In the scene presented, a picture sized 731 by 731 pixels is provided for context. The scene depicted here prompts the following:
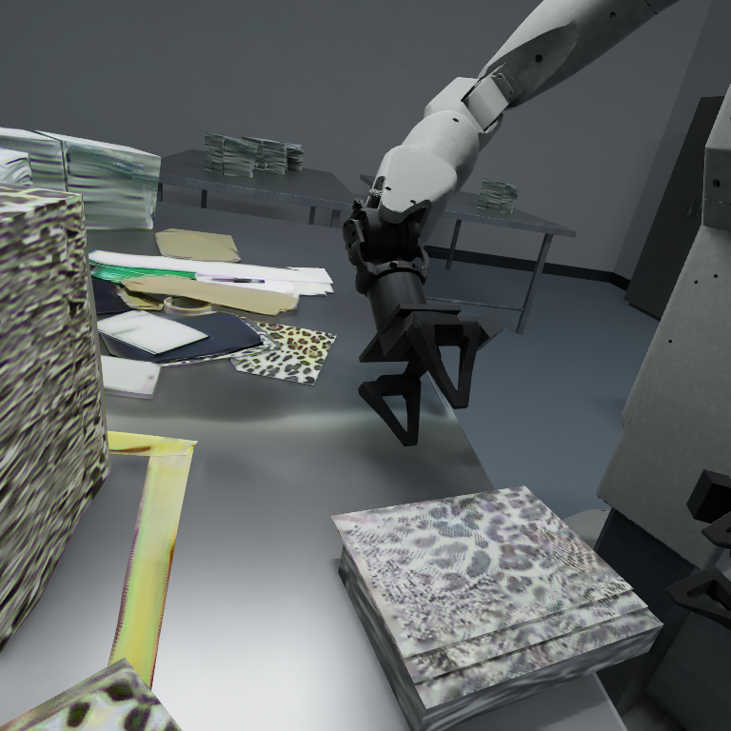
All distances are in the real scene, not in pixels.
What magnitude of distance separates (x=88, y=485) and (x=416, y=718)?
293 millimetres

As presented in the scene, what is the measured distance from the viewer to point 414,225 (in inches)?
21.39

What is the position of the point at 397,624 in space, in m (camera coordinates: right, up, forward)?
(0.020, -0.161, 0.318)

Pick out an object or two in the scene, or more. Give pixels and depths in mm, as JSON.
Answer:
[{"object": "white paper", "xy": [147, 338], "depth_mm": 693}]

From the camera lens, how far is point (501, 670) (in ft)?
1.004

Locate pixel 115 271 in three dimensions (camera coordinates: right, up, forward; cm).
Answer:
(-45.1, 16.9, 92.9)

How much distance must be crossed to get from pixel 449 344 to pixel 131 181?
1084 millimetres

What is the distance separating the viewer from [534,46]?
2.481 feet

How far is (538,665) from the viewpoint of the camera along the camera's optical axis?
1.028 feet

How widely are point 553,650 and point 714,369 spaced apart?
0.438 meters

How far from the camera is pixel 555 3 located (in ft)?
2.348

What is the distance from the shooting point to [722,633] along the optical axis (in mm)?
802

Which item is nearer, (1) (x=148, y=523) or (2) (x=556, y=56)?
(1) (x=148, y=523)

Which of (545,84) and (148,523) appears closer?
(148,523)

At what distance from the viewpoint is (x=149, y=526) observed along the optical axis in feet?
1.313

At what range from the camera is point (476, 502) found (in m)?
0.448

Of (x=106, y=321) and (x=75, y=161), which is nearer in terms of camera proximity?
(x=106, y=321)

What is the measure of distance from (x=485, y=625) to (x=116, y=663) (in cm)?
21.4
